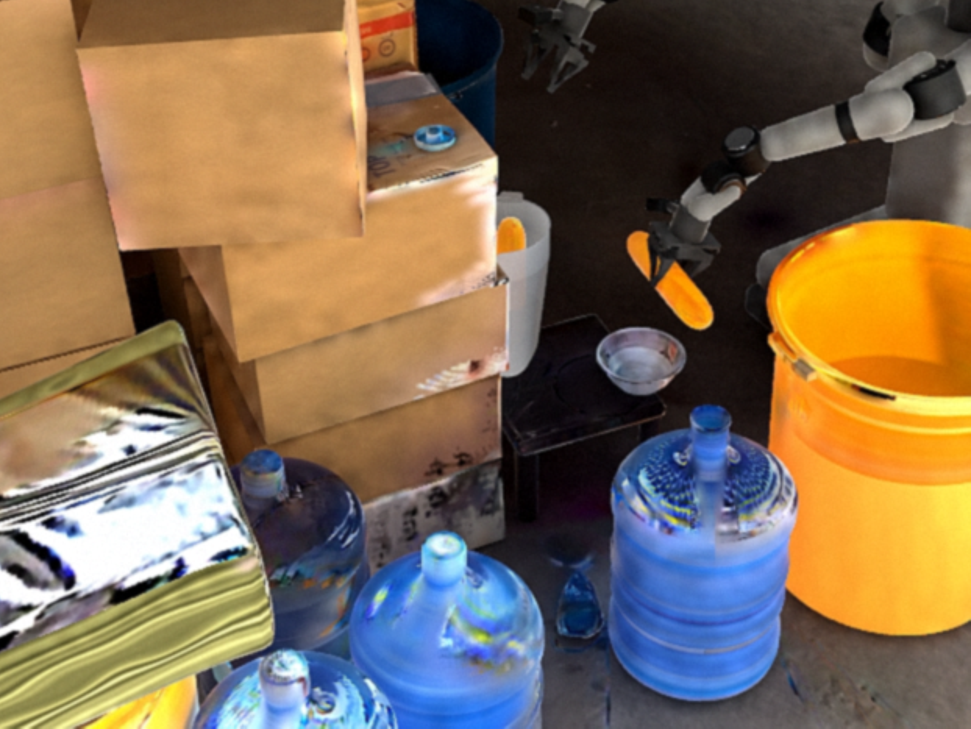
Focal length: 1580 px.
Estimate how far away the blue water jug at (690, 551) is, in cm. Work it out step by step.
True size ≈ 25.8 cm
Edges: (610, 549), (789, 555)
Size in the image = √((789 − 610)² + (555 − 549)²) = 179 px
Depth = focal length × true size ÷ size in the image = 1580 × 25.8 ÷ 179 = 227.7 cm
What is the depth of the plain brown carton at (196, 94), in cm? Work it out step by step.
True size ≈ 35.7 cm
Edges: (87, 102), (363, 82)
Size in the image = √((363 − 87)² + (102 − 82)²) = 277 px
Depth = focal length × true size ÷ size in the image = 1580 × 35.7 ÷ 277 = 203.6 cm
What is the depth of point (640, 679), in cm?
240.8
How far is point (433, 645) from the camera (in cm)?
203.5
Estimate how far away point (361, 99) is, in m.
2.188
